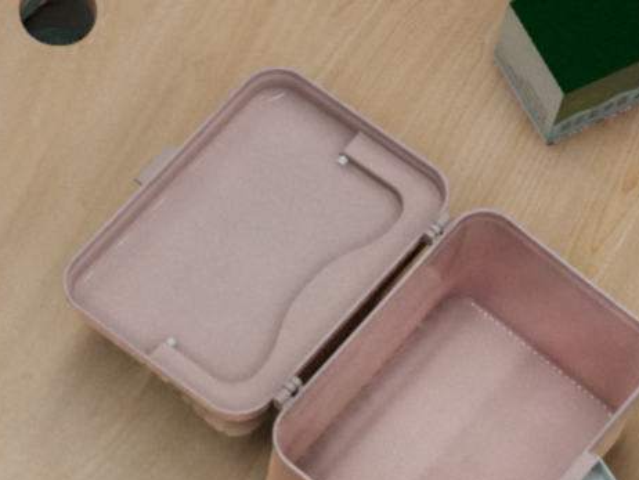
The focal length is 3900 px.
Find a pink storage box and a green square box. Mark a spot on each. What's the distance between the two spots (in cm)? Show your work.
Pink storage box: at (468, 375), depth ≈ 248.3 cm
Green square box: at (565, 68), depth ≈ 249.3 cm
Gap across the image ≈ 20.6 cm
Depth gap = 249.3 - 248.3 = 1.0 cm
Distance = √(gap across the image² + depth gap²) = √(20.6² + 1.0²) = 20.6 cm
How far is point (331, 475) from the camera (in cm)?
244.5
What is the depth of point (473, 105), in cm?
256.0
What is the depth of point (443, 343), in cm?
248.9
